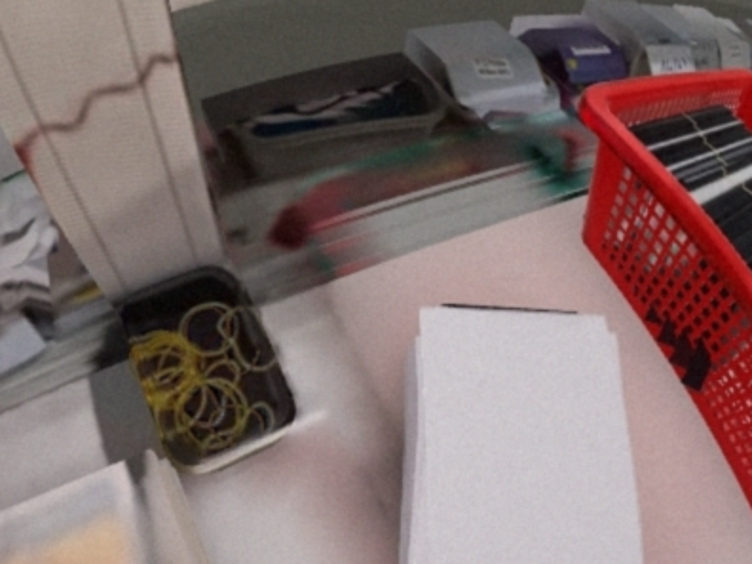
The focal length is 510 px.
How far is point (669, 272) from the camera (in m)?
0.228
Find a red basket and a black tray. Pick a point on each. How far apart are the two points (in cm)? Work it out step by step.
Red basket: pixel (751, 473), depth ≈ 22.5 cm
Black tray: pixel (177, 293), depth ≈ 24.5 cm
Difference across the image ≈ 34.8 cm
Depth difference = 24.5 − 22.5 = 2.0 cm
Total distance = √(difference across the image² + depth difference²) = √(34.8² + 2.0²) = 34.9 cm
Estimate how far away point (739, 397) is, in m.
0.205
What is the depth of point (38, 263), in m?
0.283
